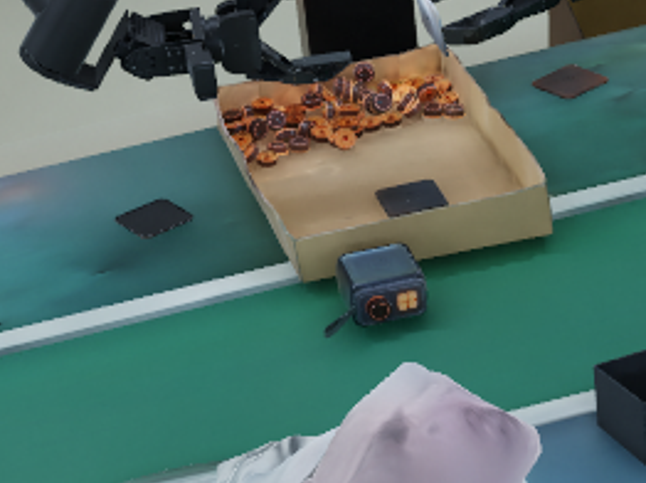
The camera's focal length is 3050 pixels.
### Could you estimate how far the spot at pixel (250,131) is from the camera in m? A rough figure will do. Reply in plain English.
That's 3.8 m.

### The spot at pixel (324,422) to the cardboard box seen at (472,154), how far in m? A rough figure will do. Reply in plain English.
Just about 0.6 m.

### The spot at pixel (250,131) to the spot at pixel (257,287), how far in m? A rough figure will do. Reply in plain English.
roughly 0.4 m

